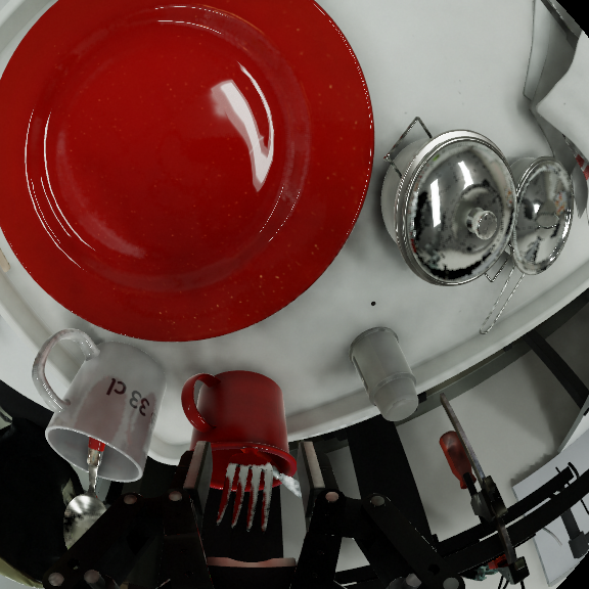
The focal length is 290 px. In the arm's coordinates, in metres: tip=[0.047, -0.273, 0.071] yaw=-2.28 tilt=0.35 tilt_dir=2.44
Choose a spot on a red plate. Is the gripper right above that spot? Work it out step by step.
Red plate: at (270, 112)
Spot straight below the gripper: (254, 339)
Error right in the picture ≈ 0.010 m
Error up in the picture ≈ 0.164 m
Picture right, in the arm's axes = (cos(yaw), sin(yaw)) = (cos(-2.28), sin(-2.28)) = (-0.651, -0.759)
Picture up, in the arm's axes = (-sin(yaw), cos(yaw)) = (0.759, -0.651)
Move = error right × picture right + error up × picture up = 0.010 × (-0.651, -0.759) + 0.164 × (0.759, -0.651) = (0.118, -0.114) m
Target = tip + move = (0.047, -0.273) + (0.118, -0.114) = (0.165, -0.387) m
Length of the move = √(0.118² + (-0.114)²) = 0.164 m
Lined up (within 0.02 m)? 0.164 ≥ 0.02, so no
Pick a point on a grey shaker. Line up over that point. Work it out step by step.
Grey shaker: at (369, 357)
Spot straight below the gripper: (254, 339)
Error right in the picture ≈ 0.088 m
Error up in the picture ≈ 0.000 m
Picture right, in the arm's axes = (cos(yaw), sin(yaw)) = (cos(-2.28), sin(-2.28)) = (-0.651, -0.759)
Picture up, in the arm's axes = (-sin(yaw), cos(yaw)) = (0.759, -0.651)
Move = error right × picture right + error up × picture up = 0.088 × (-0.651, -0.759) + 0.000 × (0.759, -0.651) = (-0.057, -0.067) m
Target = tip + move = (0.047, -0.273) + (-0.057, -0.067) = (-0.010, -0.340) m
Length of the move = √((-0.057)² + (-0.067)²) = 0.088 m
Lined up before the move (within 0.02 m)? 0.088 ≥ 0.02, so no
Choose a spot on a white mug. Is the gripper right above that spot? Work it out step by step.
White mug: at (118, 398)
Spot straight below the gripper: (254, 339)
Error right in the picture ≈ -0.099 m
Error up in the picture ≈ -0.011 m
Picture right, in the arm's axes = (cos(yaw), sin(yaw)) = (cos(-2.28), sin(-2.28)) = (-0.651, -0.759)
Picture up, in the arm's axes = (-sin(yaw), cos(yaw)) = (0.759, -0.651)
Move = error right × picture right + error up × picture up = -0.099 × (-0.651, -0.759) + (-0.011) × (0.759, -0.651) = (0.056, 0.082) m
Target = tip + move = (0.047, -0.273) + (0.056, 0.082) = (0.103, -0.191) m
Length of the move = √(0.056² + 0.082²) = 0.099 m
Lined up (within 0.02 m)? 0.099 ≥ 0.02, so no
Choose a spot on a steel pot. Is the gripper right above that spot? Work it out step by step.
Steel pot: at (395, 187)
Spot straight below the gripper: (254, 339)
Error right in the picture ≈ 0.082 m
Error up in the picture ≈ 0.126 m
Picture right, in the arm's axes = (cos(yaw), sin(yaw)) = (cos(-2.28), sin(-2.28)) = (-0.651, -0.759)
Picture up, in the arm's axes = (-sin(yaw), cos(yaw)) = (0.759, -0.651)
Move = error right × picture right + error up × picture up = 0.082 × (-0.651, -0.759) + 0.126 × (0.759, -0.651) = (0.042, -0.144) m
Target = tip + move = (0.047, -0.273) + (0.042, -0.144) = (0.089, -0.417) m
Length of the move = √(0.042² + (-0.144)²) = 0.150 m
Lined up (within 0.02 m)? 0.150 ≥ 0.02, so no
